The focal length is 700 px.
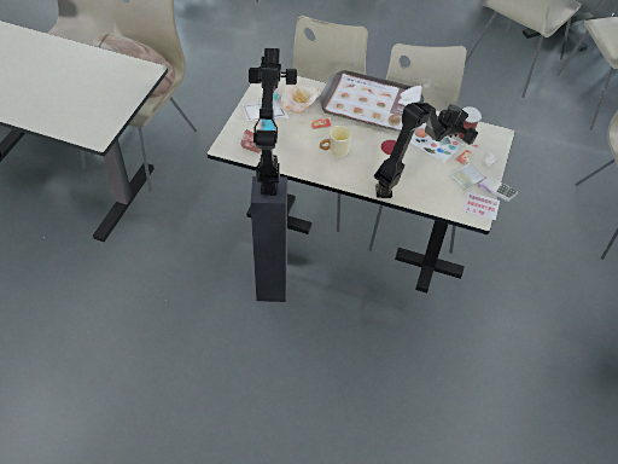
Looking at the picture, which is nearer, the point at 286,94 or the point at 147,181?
the point at 286,94

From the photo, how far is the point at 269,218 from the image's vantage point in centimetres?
283.4

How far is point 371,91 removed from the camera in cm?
316.2

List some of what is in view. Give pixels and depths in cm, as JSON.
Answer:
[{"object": "pale rectangular packet", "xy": [472, 177], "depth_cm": 285.7}, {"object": "printed tray liner", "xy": [347, 102], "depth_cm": 311.5}, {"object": "chair", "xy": [613, 141], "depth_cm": 348.0}, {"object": "dark tray", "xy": [337, 76], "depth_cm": 321.0}]

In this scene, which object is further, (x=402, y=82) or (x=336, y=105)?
(x=402, y=82)

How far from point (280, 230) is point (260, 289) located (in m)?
0.469

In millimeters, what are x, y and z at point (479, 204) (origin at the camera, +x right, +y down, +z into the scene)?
(679, -108, 2777)

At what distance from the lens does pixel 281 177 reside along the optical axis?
2844 mm

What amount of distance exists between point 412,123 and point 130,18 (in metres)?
1.768

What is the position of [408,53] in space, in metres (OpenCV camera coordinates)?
(0.458, -0.820, 3.217)

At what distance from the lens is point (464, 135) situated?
2.976m

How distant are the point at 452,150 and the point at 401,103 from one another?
0.332m

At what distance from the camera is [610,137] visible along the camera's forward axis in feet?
11.461

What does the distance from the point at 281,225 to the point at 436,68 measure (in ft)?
3.596

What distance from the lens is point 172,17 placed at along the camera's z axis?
3.438 meters

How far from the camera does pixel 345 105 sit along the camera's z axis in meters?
3.100

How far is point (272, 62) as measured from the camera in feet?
8.450

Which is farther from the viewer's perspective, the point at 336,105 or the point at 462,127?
the point at 336,105
